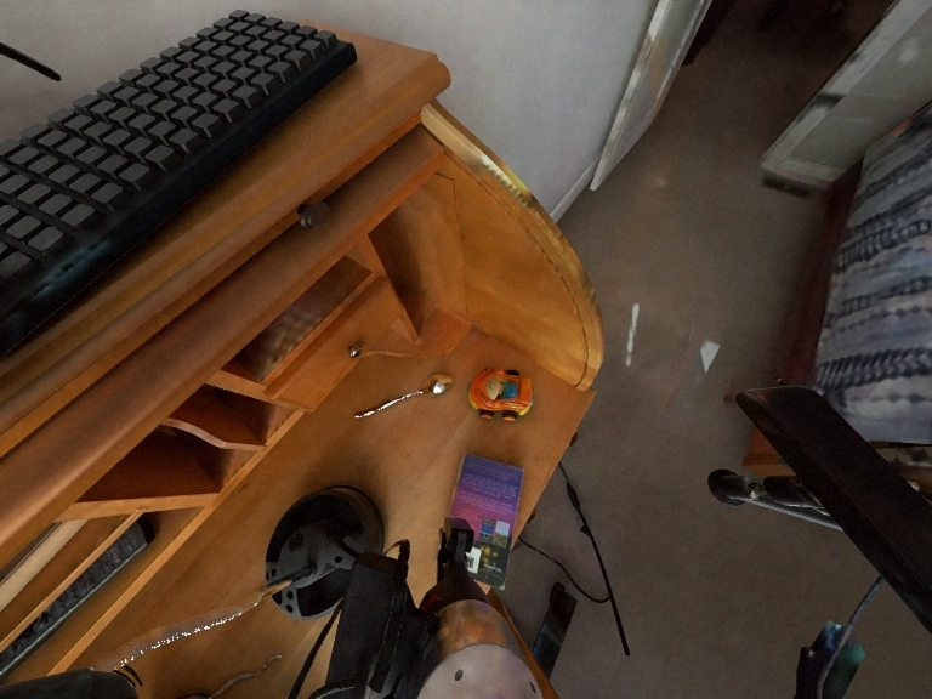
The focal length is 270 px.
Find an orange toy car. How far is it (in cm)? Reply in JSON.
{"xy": [507, 396], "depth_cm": 49.7}
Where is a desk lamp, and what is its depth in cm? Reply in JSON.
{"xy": [336, 538], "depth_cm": 39.4}
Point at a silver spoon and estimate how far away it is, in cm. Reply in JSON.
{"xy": [439, 380], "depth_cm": 53.7}
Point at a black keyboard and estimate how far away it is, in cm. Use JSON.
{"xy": [57, 240], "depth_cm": 14.5}
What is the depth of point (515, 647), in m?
0.18
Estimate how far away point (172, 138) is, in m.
0.18
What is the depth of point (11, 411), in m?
0.14
